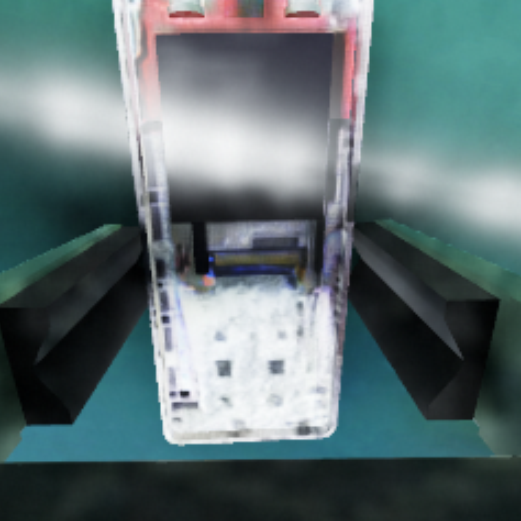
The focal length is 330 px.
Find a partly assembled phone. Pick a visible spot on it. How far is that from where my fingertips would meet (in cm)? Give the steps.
Where the fingertips would meet: pixel (248, 254), depth ≈ 10.2 cm
Partly assembled phone: pixel (258, 322), depth ≈ 10.0 cm
Ahead = object depth − fingertip depth = 10.0 − 10.2 = -0.2 cm
Right of the fingertips ≈ 0.3 cm
Down from the fingertips ≈ 2.1 cm
Distance = √(ahead² + right² + down²) = √((-0.2)² + 0.3² + 2.1²) = 2.1 cm
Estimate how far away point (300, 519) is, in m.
0.019
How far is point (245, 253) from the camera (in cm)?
9.3
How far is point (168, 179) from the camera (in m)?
0.086
